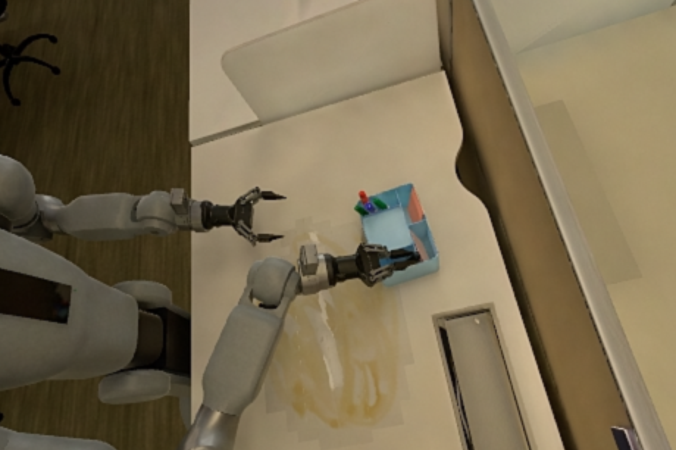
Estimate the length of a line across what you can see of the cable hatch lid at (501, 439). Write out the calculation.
Real span: about 10.4 cm
Endpoints: (473, 447), (524, 434)
Apparent span = sqrt((524 - 473)^2 + (447 - 434)^2) = 53 px
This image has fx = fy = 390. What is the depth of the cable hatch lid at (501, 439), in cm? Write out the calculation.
Distance = focal length * real span / apparent span = 390 * 10.4 / 53 = 76.5 cm
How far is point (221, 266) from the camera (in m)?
1.050
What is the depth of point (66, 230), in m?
0.909
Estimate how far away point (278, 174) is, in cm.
110.9
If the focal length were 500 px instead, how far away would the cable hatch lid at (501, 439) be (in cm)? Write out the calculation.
Distance = focal length * real span / apparent span = 500 * 10.4 / 53 = 98.1 cm
